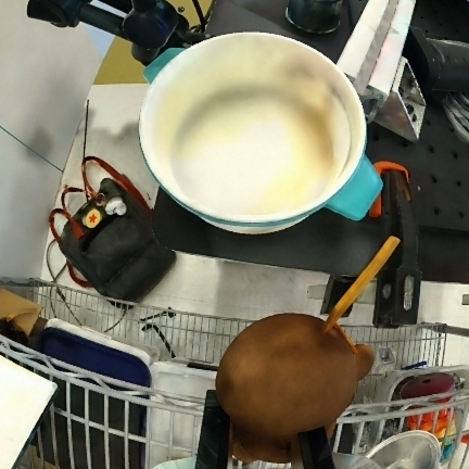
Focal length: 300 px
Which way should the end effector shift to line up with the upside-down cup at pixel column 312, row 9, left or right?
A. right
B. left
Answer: A. right
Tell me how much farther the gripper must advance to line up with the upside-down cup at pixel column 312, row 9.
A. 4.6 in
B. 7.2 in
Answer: B. 7.2 in
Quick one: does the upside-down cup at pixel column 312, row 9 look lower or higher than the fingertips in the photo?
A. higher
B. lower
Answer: A. higher
